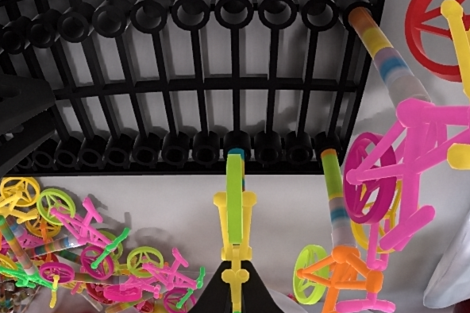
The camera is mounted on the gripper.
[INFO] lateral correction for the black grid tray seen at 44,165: Left.
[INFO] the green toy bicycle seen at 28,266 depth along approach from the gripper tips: 73 millimeters.
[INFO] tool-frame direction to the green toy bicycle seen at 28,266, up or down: Down.
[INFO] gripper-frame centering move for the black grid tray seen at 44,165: 105 millimeters to the left, 12 millimeters up.
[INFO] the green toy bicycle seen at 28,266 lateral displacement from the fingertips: 156 millimeters to the left.
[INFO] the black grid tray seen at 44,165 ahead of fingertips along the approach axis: 62 millimeters.
